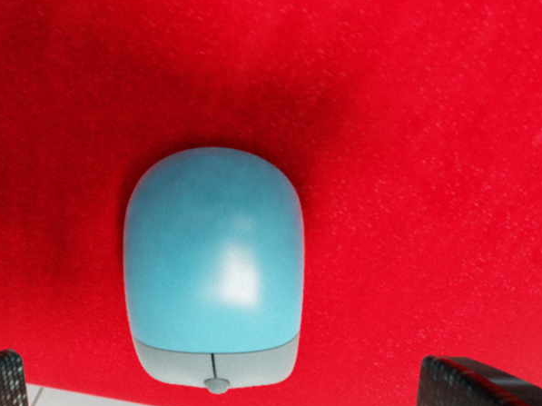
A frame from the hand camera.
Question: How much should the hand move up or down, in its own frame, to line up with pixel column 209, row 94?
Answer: 6.6 centimeters up

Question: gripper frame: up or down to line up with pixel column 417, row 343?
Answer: down

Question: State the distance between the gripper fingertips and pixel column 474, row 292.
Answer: roughly 12.0 centimeters

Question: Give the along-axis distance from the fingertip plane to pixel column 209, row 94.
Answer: roughly 4.9 centimeters

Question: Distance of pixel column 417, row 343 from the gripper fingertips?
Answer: roughly 11.9 centimeters

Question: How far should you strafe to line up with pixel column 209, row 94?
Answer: 0.6 centimeters left

